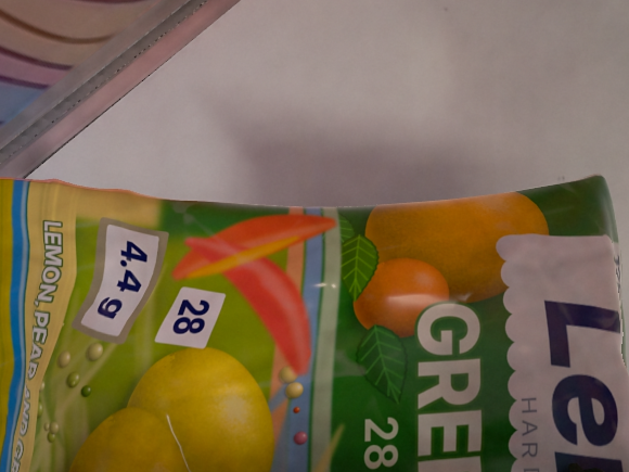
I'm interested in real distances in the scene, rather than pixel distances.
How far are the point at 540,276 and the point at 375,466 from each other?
4.6 cm

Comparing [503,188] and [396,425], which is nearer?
[396,425]

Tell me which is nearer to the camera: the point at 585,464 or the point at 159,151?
the point at 585,464

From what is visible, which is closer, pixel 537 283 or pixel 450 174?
pixel 537 283

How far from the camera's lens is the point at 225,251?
86 millimetres

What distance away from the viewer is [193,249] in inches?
3.43

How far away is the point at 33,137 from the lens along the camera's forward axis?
0.271 metres

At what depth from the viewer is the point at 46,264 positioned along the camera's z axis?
0.302 ft

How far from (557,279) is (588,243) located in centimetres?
1.4

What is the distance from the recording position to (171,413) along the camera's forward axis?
2.90 inches

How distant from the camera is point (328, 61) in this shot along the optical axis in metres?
0.202

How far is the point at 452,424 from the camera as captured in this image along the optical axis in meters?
0.074

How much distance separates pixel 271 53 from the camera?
204 millimetres

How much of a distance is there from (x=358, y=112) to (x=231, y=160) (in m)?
0.061

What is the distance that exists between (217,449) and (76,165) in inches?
6.78

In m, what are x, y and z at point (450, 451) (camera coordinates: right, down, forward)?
(0.024, 0.037, 0.074)

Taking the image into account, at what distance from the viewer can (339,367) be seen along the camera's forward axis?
0.076m

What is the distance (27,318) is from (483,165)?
172 mm

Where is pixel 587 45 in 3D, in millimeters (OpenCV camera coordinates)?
(125, -88, 194)

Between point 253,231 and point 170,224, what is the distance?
0.018 m

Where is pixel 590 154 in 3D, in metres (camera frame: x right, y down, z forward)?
(0.122, -0.036, 0.186)
